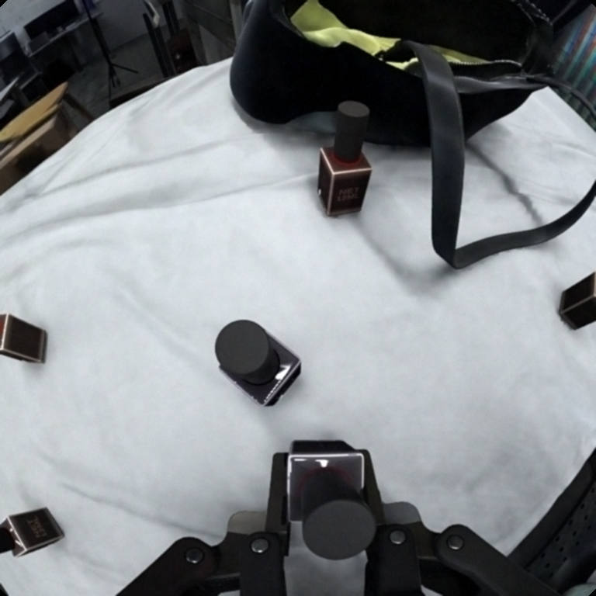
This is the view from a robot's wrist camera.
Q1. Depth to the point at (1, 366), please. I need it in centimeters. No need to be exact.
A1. Around 15 centimeters.

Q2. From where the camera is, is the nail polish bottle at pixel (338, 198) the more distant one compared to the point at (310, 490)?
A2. yes

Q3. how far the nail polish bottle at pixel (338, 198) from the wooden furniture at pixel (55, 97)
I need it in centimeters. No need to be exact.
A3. 175 centimeters or so.

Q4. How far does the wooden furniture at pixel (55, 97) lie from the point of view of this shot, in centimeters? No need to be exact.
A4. Approximately 84 centimeters.

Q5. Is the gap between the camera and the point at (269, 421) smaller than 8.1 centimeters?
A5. no

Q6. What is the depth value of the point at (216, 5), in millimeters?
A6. The camera is 654 millimeters from the point at (216, 5).

